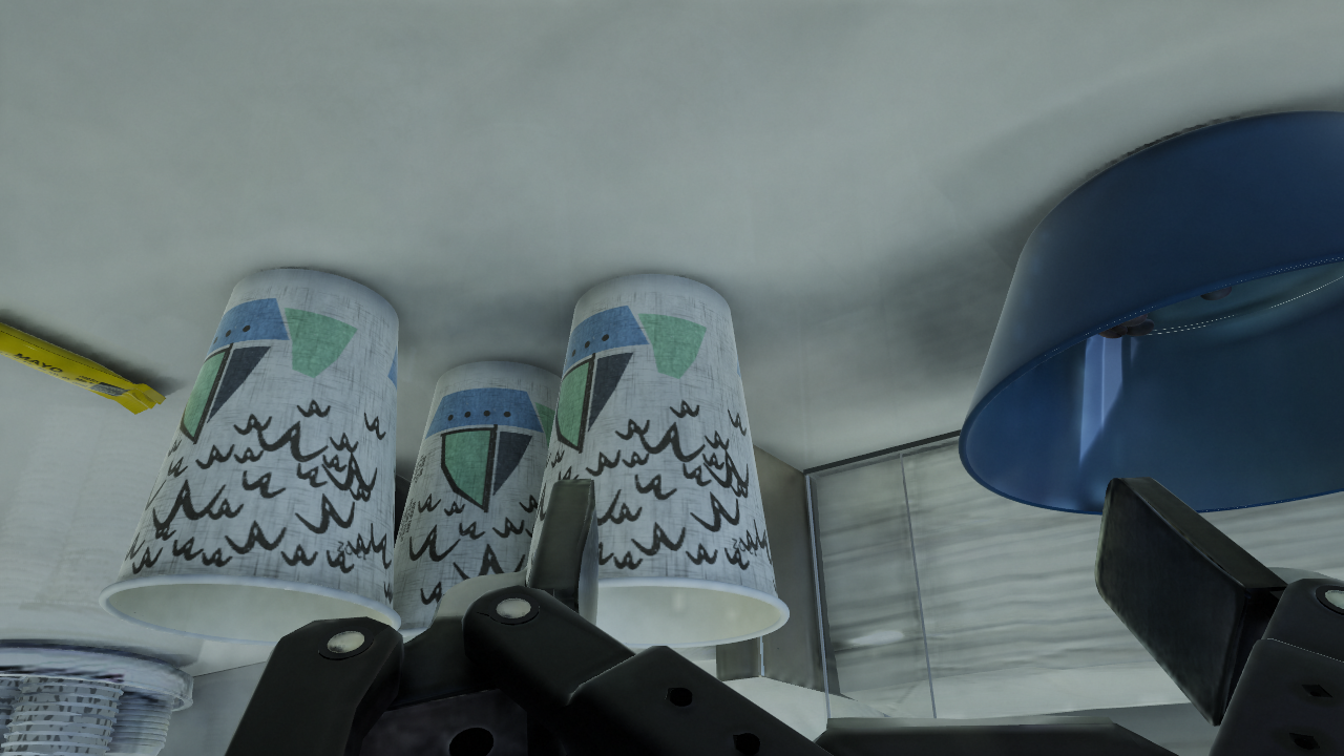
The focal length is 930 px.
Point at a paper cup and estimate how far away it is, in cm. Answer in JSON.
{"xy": [315, 503], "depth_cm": 28.3}
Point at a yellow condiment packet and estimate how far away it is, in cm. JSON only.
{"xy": [26, 348], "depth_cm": 35.7}
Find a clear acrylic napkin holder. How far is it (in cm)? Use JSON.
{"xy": [855, 579], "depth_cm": 45.2}
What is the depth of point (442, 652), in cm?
11.3
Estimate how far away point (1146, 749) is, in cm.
9.3
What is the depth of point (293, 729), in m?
0.092
